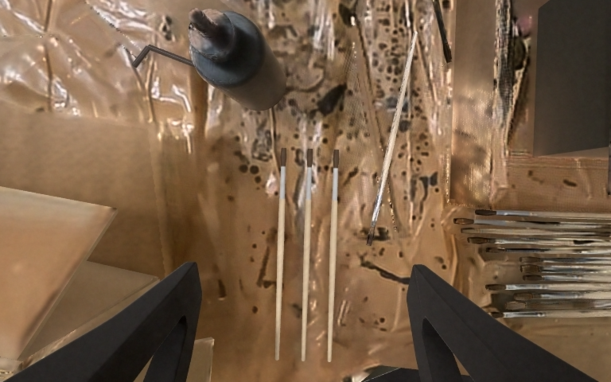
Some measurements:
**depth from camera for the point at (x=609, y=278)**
31.5 centimeters

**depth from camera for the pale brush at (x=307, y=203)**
31.5 centimeters

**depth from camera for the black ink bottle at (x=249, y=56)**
21.9 centimeters

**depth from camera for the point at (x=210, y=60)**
21.3 centimeters

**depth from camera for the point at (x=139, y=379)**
20.1 centimeters

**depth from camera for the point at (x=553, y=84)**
22.9 centimeters

